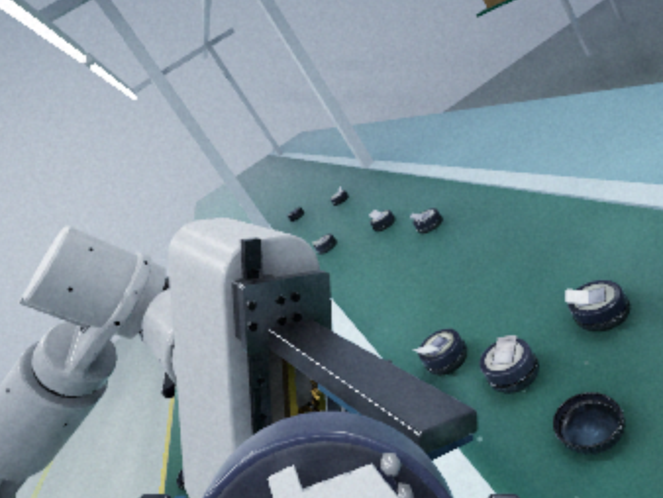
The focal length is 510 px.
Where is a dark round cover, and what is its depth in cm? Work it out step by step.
Position in the image: (587, 436)
Opposite edges: (553, 423), (625, 423)
Apparent size = 625 − 553 = 72 px
True size ≈ 5.8 cm
Distance = focal length × true size ÷ apparent size = 510 × 5.8 ÷ 72 = 41.1 cm
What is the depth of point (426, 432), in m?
0.12
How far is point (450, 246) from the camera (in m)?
0.86
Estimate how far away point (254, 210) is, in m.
1.62
